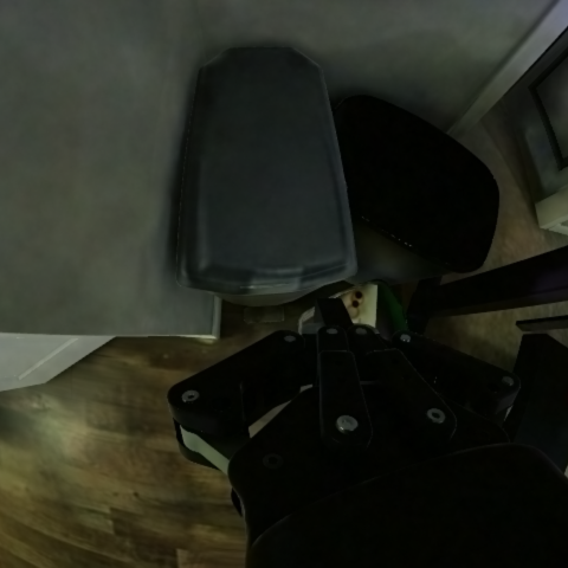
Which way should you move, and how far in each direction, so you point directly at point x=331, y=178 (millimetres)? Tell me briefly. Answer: Just 52 millimeters to the right and 77 millimeters up.
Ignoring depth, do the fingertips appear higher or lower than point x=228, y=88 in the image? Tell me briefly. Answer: In the image, the fingertips appear lower than point x=228, y=88.
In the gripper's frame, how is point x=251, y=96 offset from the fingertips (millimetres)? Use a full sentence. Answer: The gripper should go 64 millimeters to the left, 211 millimeters up and 341 millimeters forward.
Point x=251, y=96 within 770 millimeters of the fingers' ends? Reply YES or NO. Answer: YES
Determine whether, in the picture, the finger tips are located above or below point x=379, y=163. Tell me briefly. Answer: In the picture, the finger tips are below point x=379, y=163.
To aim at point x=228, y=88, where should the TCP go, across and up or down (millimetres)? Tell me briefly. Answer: Shift 101 millimeters to the left and 230 millimeters up.
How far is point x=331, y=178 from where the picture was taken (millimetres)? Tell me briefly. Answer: Its depth is about 406 millimeters.
